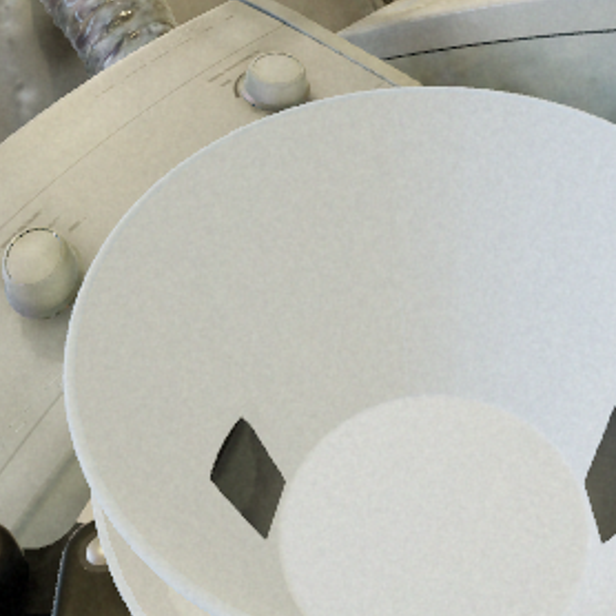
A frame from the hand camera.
[request] Which sits in front relative to the camera, the white cap at (417,594) or pixel (344,89)? Reply in plain English.
[reply] That's the white cap at (417,594).
[request] I need to know which is nearer the camera, pixel (227,78) or pixel (114,187). Reply in plain English.
[reply] pixel (114,187)
[request] In this picture, how far from the camera is pixel (227,453) in metres? Reply in plain English.
[reply] I'd say 0.070 m.
[request] Is the separation between pixel (83,40) and the camera under 0.9 m?
[reply] Yes.
[request] Let me know the depth of pixel (12,340). Report lengths in metres. Reply in plain English.
[reply] That's 0.224 m.
[request] Pixel (78,3) closer than 0.6 m to the lens?
[reply] Yes.
